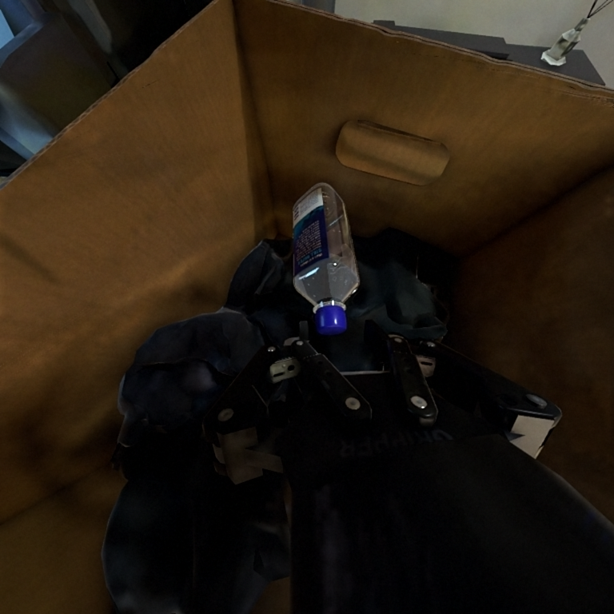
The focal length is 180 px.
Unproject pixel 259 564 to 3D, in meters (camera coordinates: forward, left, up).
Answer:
(0.115, 0.031, -0.166)

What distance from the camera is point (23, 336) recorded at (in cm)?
9.5

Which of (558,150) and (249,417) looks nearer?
(249,417)

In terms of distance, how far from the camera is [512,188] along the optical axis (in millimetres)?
169

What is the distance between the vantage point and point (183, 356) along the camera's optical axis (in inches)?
7.33

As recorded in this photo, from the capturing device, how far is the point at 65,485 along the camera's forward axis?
14.5 cm

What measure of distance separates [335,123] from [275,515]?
1.074 ft

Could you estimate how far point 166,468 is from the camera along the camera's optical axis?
0.155 metres

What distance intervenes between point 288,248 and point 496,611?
12.85 inches

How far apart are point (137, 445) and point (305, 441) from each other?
0.189 m

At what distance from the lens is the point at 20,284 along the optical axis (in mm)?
88

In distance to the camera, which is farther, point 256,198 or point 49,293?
point 256,198

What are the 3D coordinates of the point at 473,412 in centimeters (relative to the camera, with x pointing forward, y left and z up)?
(8.7, -8.1, -5.1)

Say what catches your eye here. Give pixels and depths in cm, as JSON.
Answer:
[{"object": "bottle", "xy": [332, 274], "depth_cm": 16.6}]

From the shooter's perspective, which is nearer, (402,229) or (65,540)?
(65,540)

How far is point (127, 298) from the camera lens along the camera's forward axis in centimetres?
14.0

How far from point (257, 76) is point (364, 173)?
13.2 cm

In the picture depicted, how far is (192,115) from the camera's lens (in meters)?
0.133
